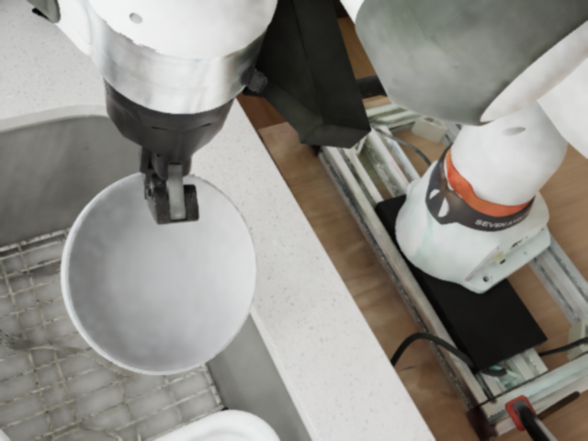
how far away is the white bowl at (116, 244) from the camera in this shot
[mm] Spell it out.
Four hundred eighty-three millimetres.
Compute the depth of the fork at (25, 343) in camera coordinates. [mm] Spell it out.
Seven hundred twenty-four millimetres.
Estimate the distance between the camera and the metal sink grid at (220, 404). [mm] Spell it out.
Seven hundred thirty-six millimetres.
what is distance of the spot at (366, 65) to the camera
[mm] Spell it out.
Two thousand one hundred eighty-eight millimetres.
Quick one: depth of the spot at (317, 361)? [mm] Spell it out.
Five hundred fifty-nine millimetres.
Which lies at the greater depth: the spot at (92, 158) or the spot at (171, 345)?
The spot at (92, 158).
